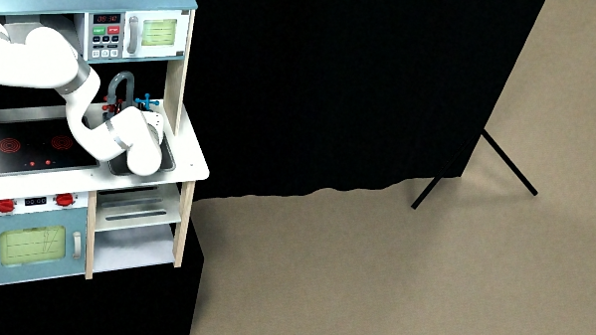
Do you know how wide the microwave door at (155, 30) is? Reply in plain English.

Something like 0.14 metres.

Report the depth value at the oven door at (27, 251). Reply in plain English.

2.20 metres.

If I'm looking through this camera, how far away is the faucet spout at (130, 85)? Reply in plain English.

I'd say 2.15 metres.

